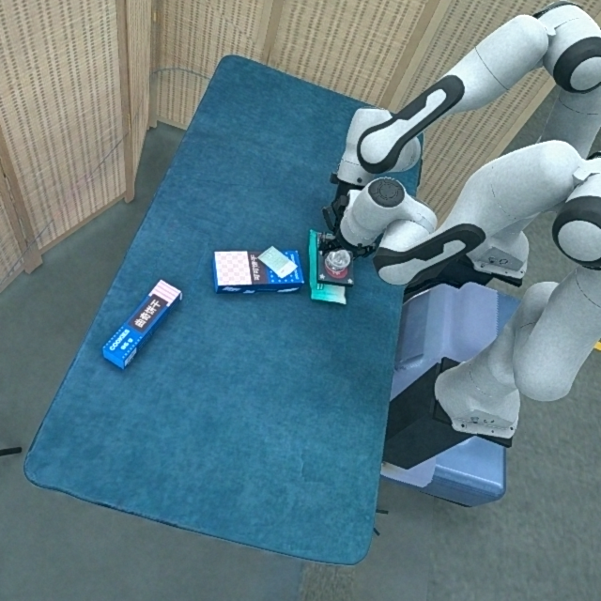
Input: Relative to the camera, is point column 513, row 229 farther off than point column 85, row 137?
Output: no
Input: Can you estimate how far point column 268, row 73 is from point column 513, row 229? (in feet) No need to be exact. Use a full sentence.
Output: In the real scene, point column 513, row 229 and point column 268, row 73 are separated by 3ft, point to point.
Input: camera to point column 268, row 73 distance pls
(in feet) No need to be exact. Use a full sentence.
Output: The estimated depth of point column 268, row 73 from the camera is 6ft.
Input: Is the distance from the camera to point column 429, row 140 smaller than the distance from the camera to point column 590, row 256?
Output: no
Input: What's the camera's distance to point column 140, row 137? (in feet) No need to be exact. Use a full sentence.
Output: The z-distance from the camera to point column 140, row 137 is 7ft.
